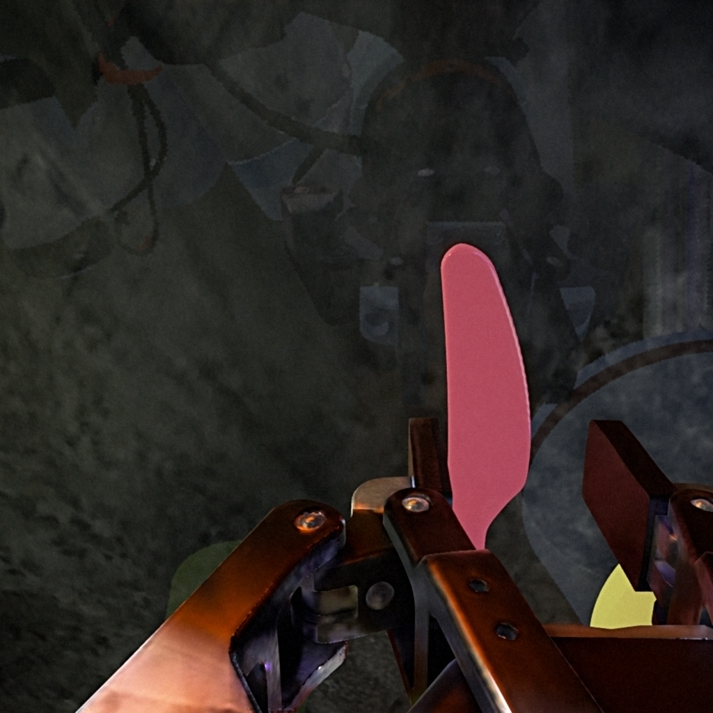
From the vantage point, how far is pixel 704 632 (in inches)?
3.74

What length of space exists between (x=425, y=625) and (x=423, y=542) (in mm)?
14

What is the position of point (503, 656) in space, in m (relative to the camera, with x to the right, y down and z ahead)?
(0.017, 0.035, 0.081)

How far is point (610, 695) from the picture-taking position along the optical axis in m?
0.083

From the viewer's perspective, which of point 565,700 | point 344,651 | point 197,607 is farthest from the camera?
point 344,651

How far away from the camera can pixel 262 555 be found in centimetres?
10.8

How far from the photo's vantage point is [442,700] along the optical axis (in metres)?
0.084

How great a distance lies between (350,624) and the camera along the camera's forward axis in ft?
0.388

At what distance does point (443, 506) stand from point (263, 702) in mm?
42

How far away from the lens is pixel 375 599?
0.121m

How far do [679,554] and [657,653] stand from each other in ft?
0.092

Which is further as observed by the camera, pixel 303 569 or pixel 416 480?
pixel 416 480

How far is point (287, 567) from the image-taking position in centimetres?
10.5

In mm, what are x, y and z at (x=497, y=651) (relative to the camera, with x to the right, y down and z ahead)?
(17, 35, 81)

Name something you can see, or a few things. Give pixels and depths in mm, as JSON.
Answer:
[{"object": "red knife", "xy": [493, 435], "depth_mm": 181}]

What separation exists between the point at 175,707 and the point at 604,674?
52mm

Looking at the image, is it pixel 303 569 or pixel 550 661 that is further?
pixel 303 569

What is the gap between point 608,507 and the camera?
0.151m
